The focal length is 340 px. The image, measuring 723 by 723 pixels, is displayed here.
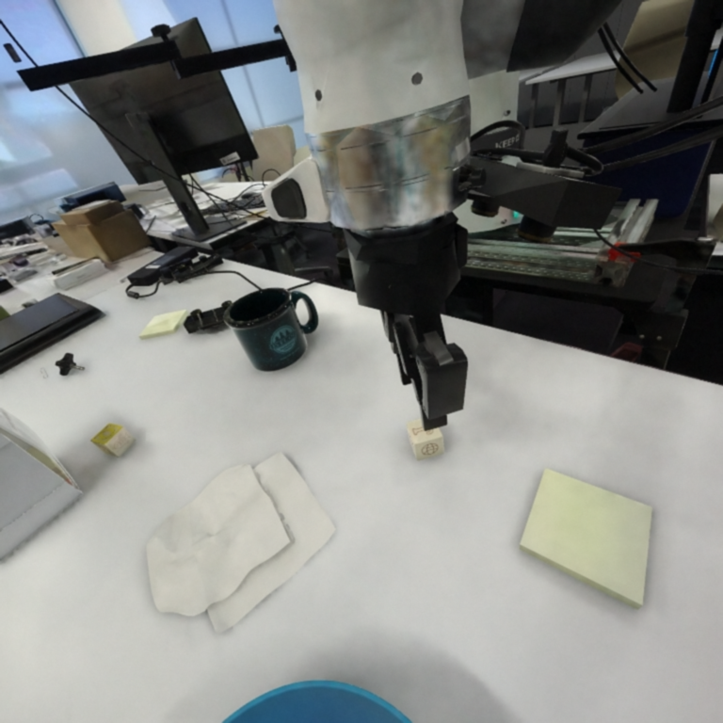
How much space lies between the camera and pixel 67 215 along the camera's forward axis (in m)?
1.173

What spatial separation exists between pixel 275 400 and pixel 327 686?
32.7 cm

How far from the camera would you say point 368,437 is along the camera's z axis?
0.388 metres

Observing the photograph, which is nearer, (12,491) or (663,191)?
(12,491)

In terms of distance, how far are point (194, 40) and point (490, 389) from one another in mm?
1207

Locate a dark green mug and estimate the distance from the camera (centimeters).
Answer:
[266,312], 55.3 centimeters

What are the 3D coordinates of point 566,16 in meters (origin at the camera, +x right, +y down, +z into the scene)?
(0.106, -0.179, 0.177)

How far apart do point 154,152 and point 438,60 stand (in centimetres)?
125.9

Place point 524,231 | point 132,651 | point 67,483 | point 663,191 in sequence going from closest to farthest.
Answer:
point 524,231 → point 132,651 → point 67,483 → point 663,191

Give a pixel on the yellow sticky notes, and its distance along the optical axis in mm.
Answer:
(604, 546), 253 mm

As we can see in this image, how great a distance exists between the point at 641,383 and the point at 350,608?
36.8 cm

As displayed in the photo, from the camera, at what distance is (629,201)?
1.947 ft

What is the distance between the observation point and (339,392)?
1.496 ft

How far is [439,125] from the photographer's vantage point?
155 mm

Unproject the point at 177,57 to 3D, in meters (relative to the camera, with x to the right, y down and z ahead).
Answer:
(-0.327, -0.539, 0.604)

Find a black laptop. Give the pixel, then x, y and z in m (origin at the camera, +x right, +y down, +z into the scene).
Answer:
[46, 324], at (-0.728, -0.086, 0.786)

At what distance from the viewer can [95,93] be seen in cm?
109.3

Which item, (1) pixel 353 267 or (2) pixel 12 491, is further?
(2) pixel 12 491

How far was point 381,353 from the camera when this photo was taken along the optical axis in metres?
0.501

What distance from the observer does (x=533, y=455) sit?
1.084 feet

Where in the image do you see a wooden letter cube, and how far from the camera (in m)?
(431, 444), 0.338 m

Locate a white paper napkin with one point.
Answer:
(246, 531)
